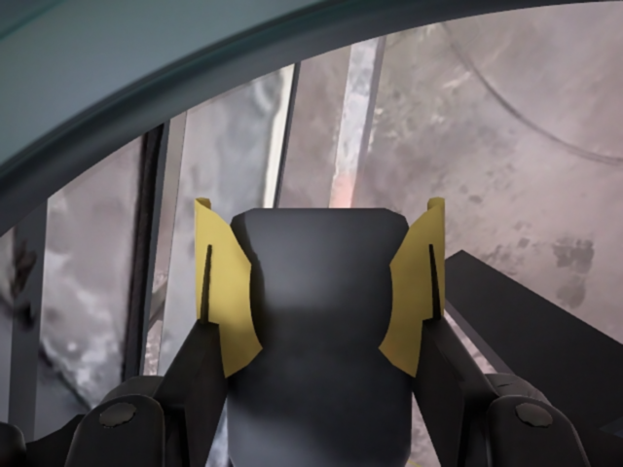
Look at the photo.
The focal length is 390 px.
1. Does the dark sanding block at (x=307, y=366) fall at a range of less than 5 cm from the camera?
No
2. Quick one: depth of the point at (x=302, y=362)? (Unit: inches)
3.9 in
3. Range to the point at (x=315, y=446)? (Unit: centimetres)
10.1 cm
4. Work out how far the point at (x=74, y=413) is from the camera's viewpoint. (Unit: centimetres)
23.9 cm
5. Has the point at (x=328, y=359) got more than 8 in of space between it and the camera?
No
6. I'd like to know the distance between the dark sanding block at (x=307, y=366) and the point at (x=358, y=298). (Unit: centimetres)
2.1 cm
